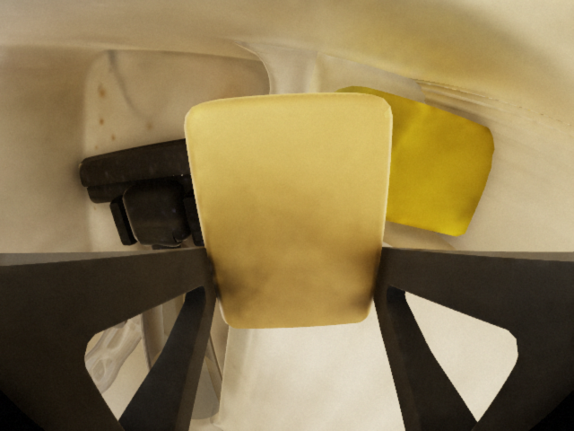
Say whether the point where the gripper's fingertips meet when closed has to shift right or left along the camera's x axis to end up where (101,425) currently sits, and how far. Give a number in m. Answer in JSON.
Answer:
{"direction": "left", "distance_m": 0.027}

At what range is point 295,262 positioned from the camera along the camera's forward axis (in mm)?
74

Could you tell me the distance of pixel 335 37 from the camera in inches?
3.88

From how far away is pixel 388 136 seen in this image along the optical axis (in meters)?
0.06

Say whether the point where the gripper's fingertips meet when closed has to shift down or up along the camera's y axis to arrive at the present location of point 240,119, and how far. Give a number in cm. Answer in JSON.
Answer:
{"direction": "up", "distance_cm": 3.6}

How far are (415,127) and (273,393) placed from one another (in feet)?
0.83

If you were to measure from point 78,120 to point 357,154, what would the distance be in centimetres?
38.1

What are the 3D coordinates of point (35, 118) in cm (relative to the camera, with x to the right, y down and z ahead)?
(-27.8, -10.7, 21.6)

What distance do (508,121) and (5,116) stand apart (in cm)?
39.9

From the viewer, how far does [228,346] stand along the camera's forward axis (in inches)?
10.54

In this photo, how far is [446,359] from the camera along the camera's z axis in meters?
0.13

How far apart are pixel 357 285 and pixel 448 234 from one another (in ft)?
0.33

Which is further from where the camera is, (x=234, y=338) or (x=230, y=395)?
(x=230, y=395)

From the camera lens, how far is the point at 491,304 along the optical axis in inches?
1.26

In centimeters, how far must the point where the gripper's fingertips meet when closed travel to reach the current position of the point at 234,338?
20.2

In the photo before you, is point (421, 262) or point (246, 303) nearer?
point (421, 262)

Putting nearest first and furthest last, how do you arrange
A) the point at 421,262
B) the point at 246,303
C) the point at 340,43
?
the point at 421,262, the point at 246,303, the point at 340,43

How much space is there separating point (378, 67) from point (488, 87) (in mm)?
67

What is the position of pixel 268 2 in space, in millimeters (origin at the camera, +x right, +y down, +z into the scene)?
(-6, -65, 70)

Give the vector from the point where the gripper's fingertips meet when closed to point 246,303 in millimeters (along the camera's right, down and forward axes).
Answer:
(-14, 9, -7)

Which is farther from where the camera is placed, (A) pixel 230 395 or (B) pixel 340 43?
(A) pixel 230 395

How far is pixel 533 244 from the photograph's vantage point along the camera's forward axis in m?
0.11

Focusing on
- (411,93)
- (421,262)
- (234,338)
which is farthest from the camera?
(234,338)

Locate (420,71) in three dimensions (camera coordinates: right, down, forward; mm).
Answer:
(64, -69, 115)

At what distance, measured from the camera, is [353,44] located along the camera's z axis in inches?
4.05

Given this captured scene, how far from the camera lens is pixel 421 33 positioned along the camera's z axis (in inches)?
2.52

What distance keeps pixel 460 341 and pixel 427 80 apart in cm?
14.0
